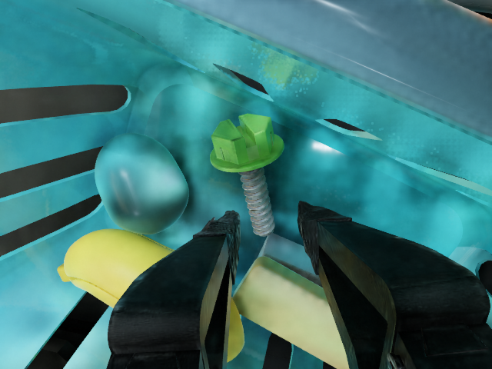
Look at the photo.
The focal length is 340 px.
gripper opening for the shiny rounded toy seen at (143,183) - 3.8 centimetres
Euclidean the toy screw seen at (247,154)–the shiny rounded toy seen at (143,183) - 4.7 centimetres
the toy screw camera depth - 13.8 centimetres
